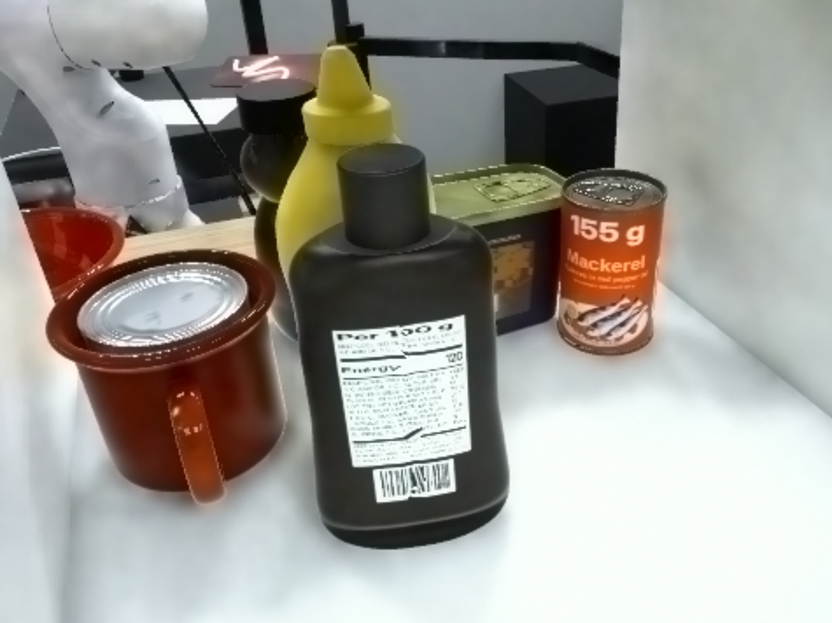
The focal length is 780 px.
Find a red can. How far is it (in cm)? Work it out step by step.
Position in the image: (594, 279)
Opposite edges: (609, 355), (614, 168)
Apparent size = √((614 - 609)² + (355 - 168)²) = 187 px
Actual size ≈ 10.0 cm
Depth = focal length · actual size / apparent size = 780 · 10.0 / 187 = 41.7 cm
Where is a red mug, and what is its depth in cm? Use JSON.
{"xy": [146, 422], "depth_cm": 31.5}
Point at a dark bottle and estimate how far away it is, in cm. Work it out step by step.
Position in the image: (386, 452)
Opposite edges: (306, 391), (497, 373)
Apparent size = √((497 - 306)² + (391 - 373)²) = 192 px
Actual size ≈ 6.8 cm
Depth = focal length · actual size / apparent size = 780 · 6.8 / 192 = 27.6 cm
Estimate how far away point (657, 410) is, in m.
0.378
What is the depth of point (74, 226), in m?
0.573
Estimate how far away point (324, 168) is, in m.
0.302
